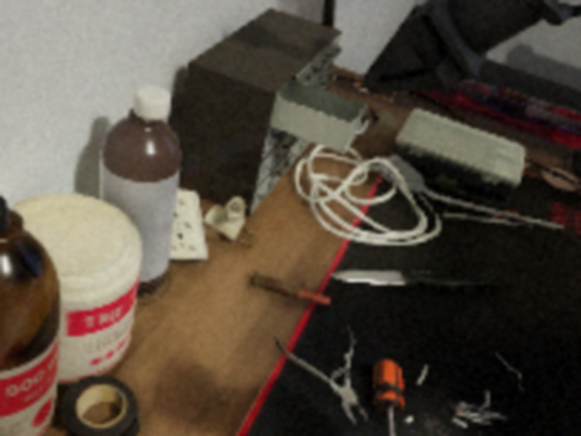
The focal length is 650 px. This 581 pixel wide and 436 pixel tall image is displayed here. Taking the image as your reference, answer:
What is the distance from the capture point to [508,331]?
2.179 ft

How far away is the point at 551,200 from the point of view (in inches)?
35.12

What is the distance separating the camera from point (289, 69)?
2.230 feet

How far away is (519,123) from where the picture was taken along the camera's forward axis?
1100 millimetres

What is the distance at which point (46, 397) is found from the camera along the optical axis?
1.371ft

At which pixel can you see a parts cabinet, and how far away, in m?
(274, 64), 0.684 m

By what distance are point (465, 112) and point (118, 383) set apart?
768 mm

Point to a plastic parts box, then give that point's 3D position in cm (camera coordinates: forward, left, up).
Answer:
(502, 175), at (82.0, -25.3, 5.3)

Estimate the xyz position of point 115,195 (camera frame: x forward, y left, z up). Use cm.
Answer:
(51.7, 14.6, 1.9)

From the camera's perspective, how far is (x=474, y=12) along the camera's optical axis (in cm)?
53.0

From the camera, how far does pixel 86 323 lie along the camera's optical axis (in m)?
0.461

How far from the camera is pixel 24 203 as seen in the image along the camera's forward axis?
1.593 feet

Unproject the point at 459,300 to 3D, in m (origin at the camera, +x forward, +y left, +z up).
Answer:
(0.686, -0.168, -0.084)

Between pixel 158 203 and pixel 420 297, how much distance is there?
0.296 meters

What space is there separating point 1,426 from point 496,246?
1.888ft
